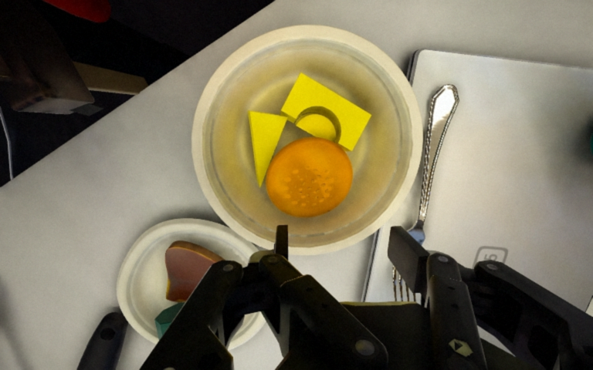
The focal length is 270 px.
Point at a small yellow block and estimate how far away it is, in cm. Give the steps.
Location: (318, 123)
Opposite edges: (298, 119), (335, 131)
Apparent span = √((335 − 298)² + (131 − 119)²) = 39 px
Physical span ≈ 3.1 cm
Depth = focal length × physical span / apparent span = 270 × 3.1 / 39 = 21.5 cm
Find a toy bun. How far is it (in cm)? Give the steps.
Location: (309, 183)
Opposite edges: (266, 177), (352, 177)
Apparent span = 352 − 266 = 86 px
Physical span ≈ 6.7 cm
Depth = focal length × physical span / apparent span = 270 × 6.7 / 86 = 21.0 cm
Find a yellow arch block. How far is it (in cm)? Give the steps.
Location: (313, 95)
Opposite edges: (289, 93), (362, 133)
Apparent span = √((362 − 289)² + (133 − 93)²) = 83 px
Physical span ≈ 6.0 cm
Depth = focal length × physical span / apparent span = 270 × 6.0 / 83 = 19.5 cm
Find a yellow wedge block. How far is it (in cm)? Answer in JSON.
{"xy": [262, 136], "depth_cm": 20.0}
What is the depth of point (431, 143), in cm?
22.0
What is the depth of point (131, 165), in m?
0.240
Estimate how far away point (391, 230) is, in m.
0.164
